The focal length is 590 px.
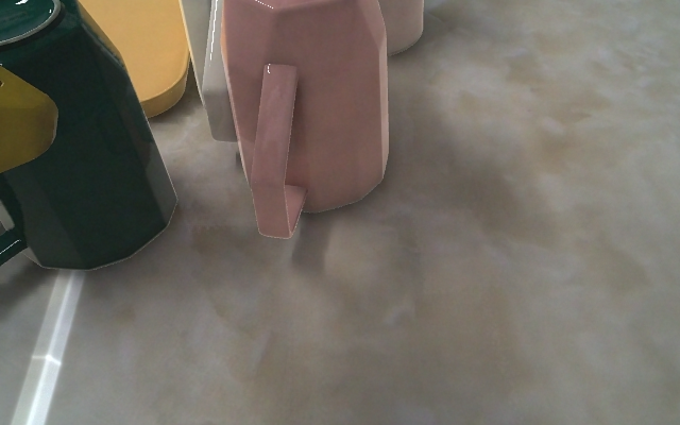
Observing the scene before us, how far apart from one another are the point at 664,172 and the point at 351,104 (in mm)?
178

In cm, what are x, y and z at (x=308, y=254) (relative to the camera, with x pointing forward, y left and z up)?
(29.1, 1.5, -2.1)

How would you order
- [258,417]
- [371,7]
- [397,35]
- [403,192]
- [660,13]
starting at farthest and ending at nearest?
[660,13] > [397,35] > [403,192] > [371,7] > [258,417]

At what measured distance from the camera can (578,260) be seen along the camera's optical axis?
281mm

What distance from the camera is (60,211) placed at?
0.260m

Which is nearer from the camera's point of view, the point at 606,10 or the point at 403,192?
the point at 403,192

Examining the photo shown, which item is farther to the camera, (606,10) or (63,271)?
(606,10)

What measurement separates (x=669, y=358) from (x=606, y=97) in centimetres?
18.0

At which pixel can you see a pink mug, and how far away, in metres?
[290, 164], 0.287 metres

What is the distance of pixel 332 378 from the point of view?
24.6 centimetres

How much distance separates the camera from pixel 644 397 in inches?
9.21

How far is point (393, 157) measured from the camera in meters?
0.336

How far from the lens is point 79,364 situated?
0.838 feet

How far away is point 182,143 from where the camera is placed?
353 mm

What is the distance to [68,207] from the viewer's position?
26.1 centimetres

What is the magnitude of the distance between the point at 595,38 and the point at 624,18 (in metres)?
0.037

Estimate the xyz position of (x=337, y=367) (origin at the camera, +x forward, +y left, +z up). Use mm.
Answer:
(249, 1, -65)

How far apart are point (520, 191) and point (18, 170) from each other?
23.8 cm
